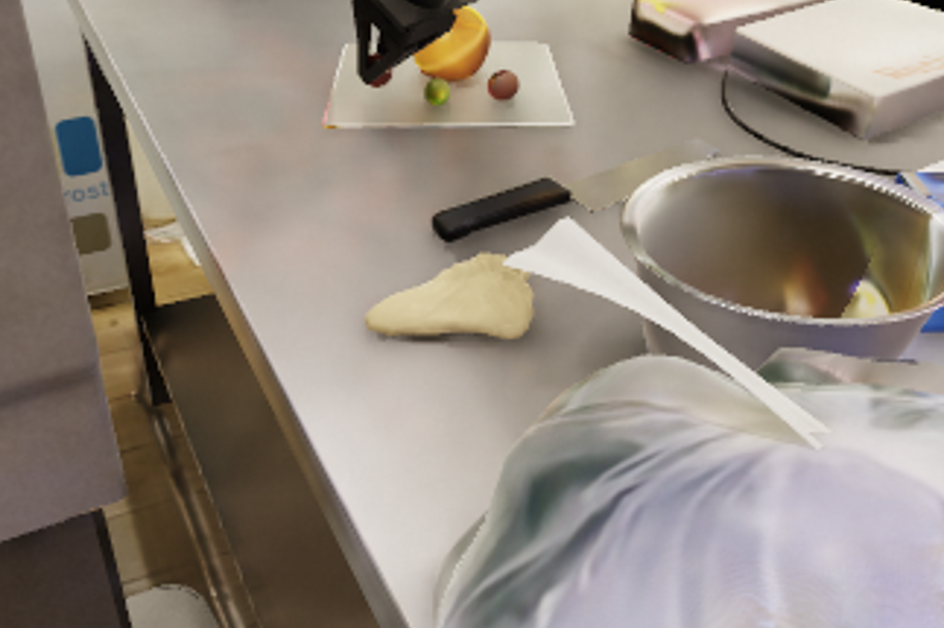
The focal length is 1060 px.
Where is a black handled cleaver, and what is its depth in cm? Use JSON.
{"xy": [629, 176], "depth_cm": 84.8}
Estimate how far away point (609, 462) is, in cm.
38.5
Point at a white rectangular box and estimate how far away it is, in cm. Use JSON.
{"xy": [933, 59], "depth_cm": 90.3}
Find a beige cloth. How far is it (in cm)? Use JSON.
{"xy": [509, 305], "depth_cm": 69.5}
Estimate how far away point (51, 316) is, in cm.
63.3
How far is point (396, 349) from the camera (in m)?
0.688
